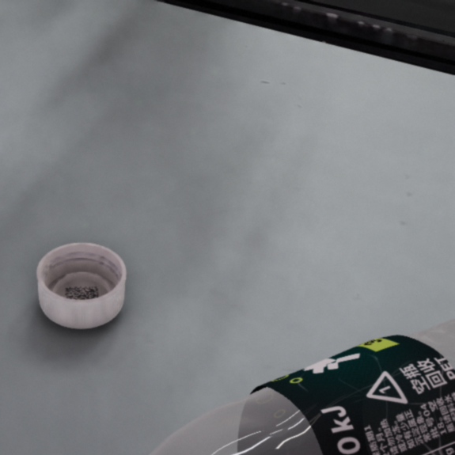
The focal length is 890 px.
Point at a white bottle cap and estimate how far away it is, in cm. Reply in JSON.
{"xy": [85, 276], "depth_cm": 31.8}
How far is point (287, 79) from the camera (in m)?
0.44
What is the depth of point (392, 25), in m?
0.50
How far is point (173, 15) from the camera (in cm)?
48.3
